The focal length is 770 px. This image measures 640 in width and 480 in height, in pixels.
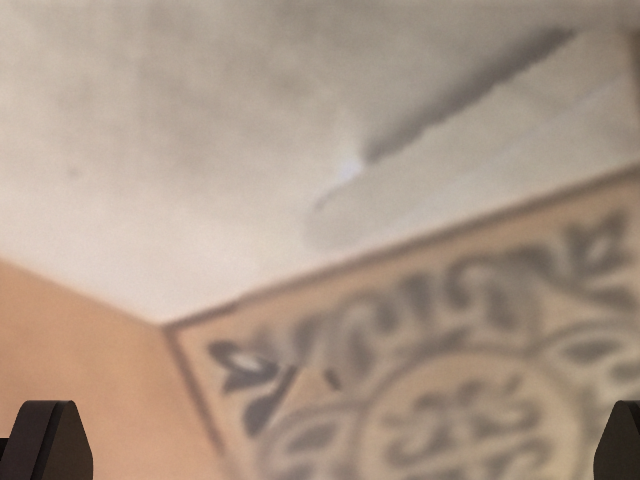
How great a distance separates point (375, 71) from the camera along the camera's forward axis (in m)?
0.157

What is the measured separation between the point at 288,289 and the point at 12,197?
0.203ft

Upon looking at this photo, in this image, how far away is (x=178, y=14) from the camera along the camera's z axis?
15.3 cm

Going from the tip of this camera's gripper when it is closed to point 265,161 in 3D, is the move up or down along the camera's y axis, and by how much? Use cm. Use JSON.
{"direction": "up", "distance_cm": 4.4}

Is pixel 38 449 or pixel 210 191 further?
pixel 210 191

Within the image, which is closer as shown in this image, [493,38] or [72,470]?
[72,470]

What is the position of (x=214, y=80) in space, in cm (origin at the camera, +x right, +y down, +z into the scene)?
(-2.1, -3.2, 15.7)

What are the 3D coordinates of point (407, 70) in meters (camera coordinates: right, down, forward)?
(0.018, -0.035, 0.158)

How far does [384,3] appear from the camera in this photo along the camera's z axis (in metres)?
0.153

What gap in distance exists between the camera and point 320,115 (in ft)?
0.524

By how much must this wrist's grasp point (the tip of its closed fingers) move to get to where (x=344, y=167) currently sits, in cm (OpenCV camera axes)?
(0.1, -4.3, 3.3)

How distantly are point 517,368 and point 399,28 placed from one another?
82 millimetres

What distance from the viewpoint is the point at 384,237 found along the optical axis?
16.9 centimetres

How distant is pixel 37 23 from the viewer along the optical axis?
15.2cm

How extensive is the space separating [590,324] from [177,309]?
9.4cm

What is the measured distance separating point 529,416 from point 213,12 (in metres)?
0.117

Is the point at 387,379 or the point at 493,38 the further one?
the point at 387,379

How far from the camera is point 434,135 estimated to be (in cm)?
16.2

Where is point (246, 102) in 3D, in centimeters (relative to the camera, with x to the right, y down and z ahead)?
(-1.5, -2.8, 15.9)

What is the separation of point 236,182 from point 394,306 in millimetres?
45

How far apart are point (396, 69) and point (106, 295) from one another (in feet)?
0.261

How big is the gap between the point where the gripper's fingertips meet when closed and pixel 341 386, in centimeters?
5.0

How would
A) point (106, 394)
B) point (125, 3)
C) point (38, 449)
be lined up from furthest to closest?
1. point (106, 394)
2. point (125, 3)
3. point (38, 449)

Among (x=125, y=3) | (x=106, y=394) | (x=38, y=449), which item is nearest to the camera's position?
(x=38, y=449)

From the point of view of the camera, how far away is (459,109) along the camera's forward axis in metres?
0.160

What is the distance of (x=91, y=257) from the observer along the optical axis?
6.60 inches

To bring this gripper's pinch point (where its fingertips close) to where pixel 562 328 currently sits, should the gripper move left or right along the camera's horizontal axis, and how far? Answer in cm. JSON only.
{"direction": "right", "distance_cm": 5.2}
